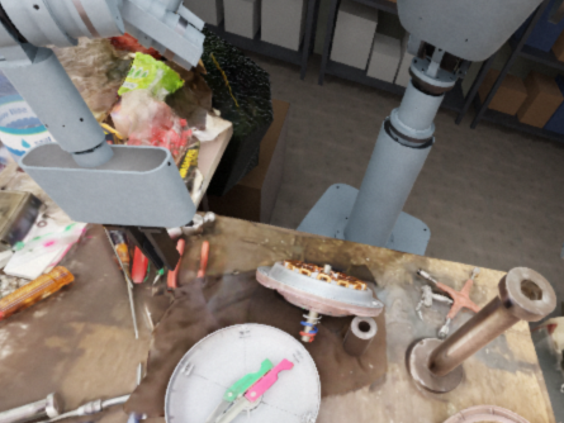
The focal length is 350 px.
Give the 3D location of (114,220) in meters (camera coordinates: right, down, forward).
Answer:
(-0.191, 0.021, 0.486)

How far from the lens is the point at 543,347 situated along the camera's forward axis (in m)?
1.43

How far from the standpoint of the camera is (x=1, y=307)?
55.4 cm

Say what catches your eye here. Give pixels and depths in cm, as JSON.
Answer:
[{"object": "round motor housing", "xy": [337, 291], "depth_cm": 46.8}]

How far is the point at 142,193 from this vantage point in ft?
1.43

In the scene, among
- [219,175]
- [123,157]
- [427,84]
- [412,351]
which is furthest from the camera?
[219,175]

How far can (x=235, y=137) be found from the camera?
958 millimetres

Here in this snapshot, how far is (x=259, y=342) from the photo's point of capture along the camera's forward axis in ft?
1.75

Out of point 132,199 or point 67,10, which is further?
point 132,199

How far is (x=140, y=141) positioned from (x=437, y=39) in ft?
2.07

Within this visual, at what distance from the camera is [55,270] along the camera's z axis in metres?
0.59

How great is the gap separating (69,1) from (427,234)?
1372mm

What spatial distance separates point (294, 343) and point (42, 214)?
455mm

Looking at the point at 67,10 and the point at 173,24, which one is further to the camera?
the point at 173,24

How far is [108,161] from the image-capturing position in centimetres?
44.0

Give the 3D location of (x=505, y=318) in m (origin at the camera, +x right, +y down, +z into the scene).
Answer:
(0.266, 0.127, 0.354)

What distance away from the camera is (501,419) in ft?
1.47

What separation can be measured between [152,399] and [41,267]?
27.9 centimetres
